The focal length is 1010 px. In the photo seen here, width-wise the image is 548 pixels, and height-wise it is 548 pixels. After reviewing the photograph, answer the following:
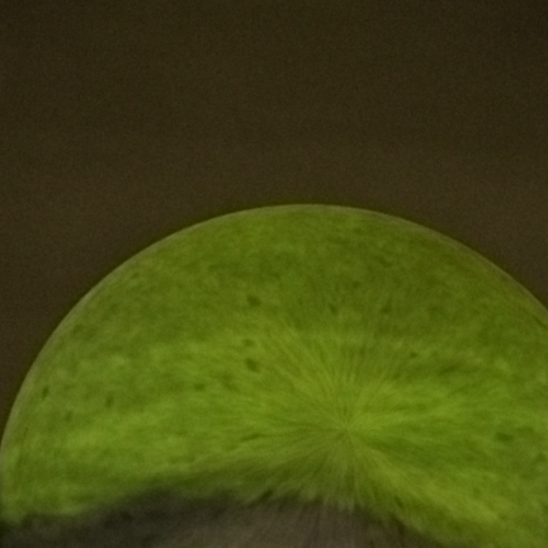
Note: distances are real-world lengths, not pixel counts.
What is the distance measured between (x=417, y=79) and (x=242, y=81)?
0.039m

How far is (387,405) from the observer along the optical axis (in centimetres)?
7.4

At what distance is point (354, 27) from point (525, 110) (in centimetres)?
4.2

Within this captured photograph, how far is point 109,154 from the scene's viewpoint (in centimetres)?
22.5

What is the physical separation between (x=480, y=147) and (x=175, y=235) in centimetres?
14.8

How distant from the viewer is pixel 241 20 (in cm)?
23.1

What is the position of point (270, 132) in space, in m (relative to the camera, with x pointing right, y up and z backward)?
(-0.001, 0.031, -0.228)

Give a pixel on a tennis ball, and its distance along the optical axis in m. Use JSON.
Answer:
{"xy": [331, 505], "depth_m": 0.071}

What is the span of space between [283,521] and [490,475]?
0.052ft

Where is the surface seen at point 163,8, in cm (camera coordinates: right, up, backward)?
(-2.5, 5.8, -23.1)

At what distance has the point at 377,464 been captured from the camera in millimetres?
72

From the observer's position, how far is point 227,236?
89 mm

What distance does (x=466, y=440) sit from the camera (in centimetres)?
7.4

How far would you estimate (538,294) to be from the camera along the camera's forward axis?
226 mm

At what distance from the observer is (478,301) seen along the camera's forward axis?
0.084m
